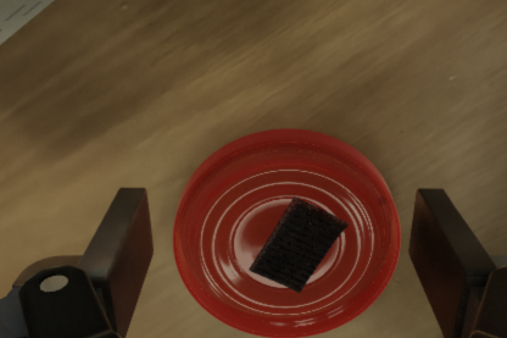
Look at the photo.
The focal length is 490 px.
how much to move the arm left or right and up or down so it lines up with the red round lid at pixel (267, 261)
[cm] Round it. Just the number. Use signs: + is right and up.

[0, -5]

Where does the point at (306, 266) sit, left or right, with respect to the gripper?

right

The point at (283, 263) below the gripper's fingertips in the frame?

yes

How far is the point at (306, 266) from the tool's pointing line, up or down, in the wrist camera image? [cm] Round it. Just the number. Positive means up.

-5

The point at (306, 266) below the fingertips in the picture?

yes

